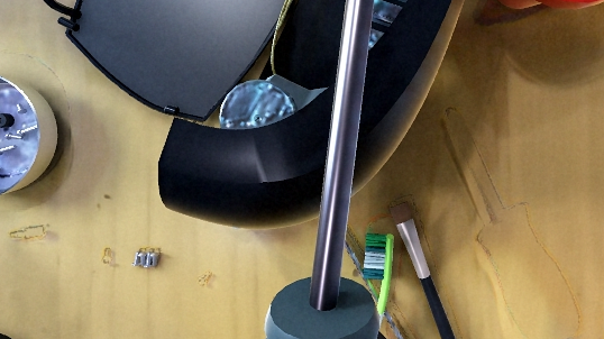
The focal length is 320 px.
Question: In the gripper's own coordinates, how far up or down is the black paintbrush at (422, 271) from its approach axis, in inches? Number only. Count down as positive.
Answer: 2.6

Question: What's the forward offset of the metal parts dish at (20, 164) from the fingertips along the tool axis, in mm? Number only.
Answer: 145

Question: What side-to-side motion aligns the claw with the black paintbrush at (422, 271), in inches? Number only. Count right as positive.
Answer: 2.4

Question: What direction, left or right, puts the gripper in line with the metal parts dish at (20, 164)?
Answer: left

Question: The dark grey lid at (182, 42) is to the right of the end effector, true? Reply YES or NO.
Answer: NO.

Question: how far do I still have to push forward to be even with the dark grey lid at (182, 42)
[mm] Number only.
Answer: 159

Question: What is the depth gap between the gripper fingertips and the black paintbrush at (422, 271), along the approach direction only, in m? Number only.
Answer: 0.128

